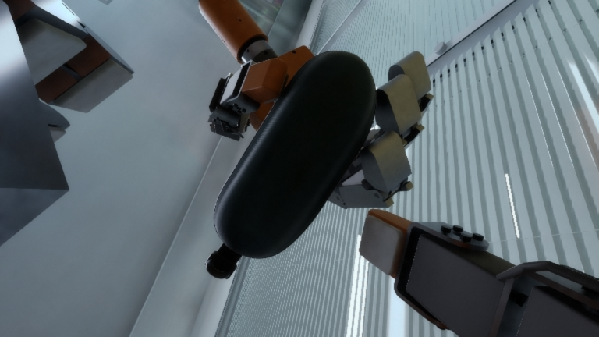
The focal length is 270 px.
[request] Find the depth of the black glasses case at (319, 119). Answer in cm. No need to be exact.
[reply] 17 centimetres.
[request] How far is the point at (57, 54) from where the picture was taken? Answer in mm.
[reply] 69 millimetres.
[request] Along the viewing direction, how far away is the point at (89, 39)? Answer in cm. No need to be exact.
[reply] 10 centimetres.
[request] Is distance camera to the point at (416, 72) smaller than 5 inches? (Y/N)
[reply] N.
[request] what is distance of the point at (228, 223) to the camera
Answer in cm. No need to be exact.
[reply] 18 centimetres.
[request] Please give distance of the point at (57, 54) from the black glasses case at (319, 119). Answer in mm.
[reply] 128 millimetres.
